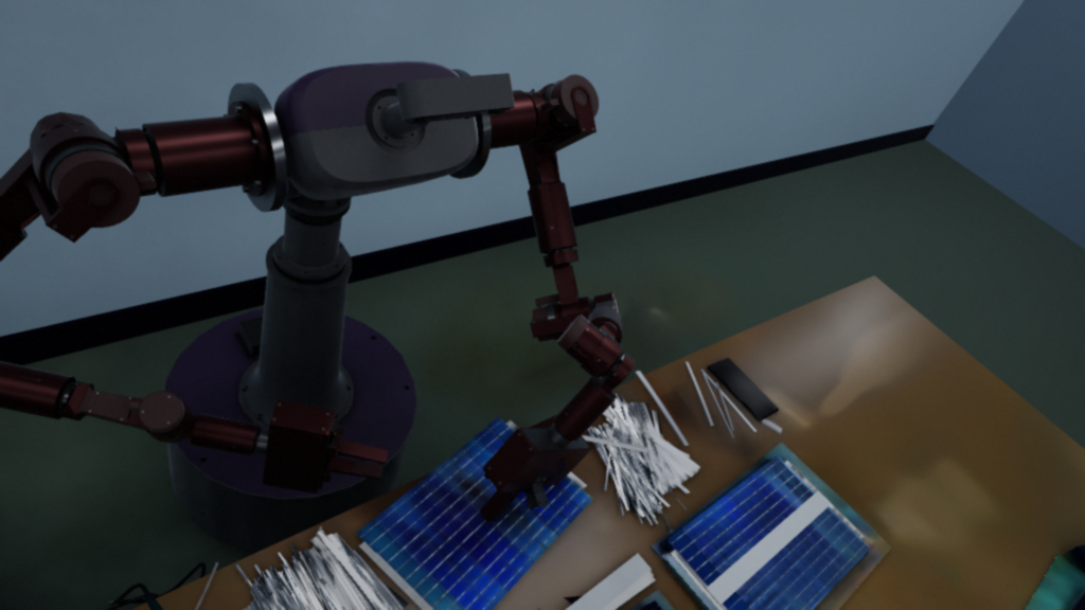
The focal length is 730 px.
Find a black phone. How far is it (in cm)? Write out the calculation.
Pixel: (734, 383)
Edges: (715, 362), (769, 416)
Apparent size = sqrt((769 - 715)^2 + (416 - 362)^2) = 76 px
True size ≈ 15.0 cm
Distance from the camera = focal length * true size / apparent size = 730 * 15.0 / 76 = 144.1 cm
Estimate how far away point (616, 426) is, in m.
1.292
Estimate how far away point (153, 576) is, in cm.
160.5
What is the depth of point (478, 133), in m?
1.147
